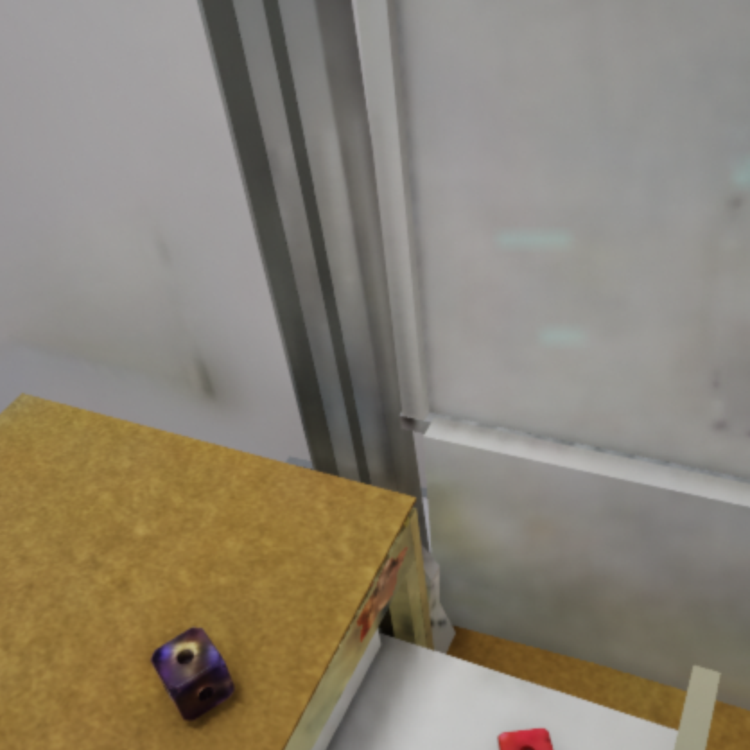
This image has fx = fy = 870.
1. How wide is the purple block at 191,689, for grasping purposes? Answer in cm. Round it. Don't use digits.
Four centimetres
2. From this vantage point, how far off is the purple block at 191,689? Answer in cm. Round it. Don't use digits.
Fifty centimetres
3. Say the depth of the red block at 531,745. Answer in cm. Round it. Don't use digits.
Fifty-six centimetres
